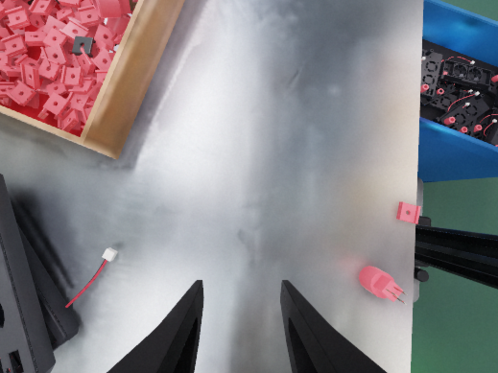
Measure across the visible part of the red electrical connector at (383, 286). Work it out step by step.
Actual size ≈ 1.7 cm
Edge pixels: (377, 297), (391, 276)
Size in the image = √((391 − 377)² + (297 − 276)²) = 25 px
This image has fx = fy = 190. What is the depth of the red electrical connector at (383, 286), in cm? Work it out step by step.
Distance from the camera = focal length × actual size ÷ size in the image = 190 × 1.7 ÷ 25 = 12.9 cm
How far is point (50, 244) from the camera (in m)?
0.15
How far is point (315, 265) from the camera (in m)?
0.14
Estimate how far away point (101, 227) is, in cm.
14.8
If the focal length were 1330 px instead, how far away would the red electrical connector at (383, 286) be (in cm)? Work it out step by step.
Distance from the camera = focal length × actual size ÷ size in the image = 1330 × 1.7 ÷ 25 = 90.4 cm
